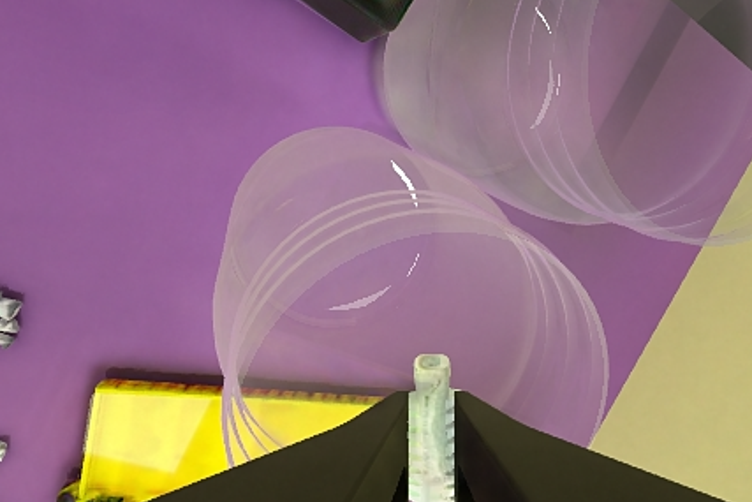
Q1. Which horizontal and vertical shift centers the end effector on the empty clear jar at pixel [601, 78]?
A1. 7.4 cm right, then 7.8 cm up.

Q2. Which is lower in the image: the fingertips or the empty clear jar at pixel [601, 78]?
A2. The fingertips.

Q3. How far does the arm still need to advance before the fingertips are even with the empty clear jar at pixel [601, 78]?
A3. 13.4 cm.

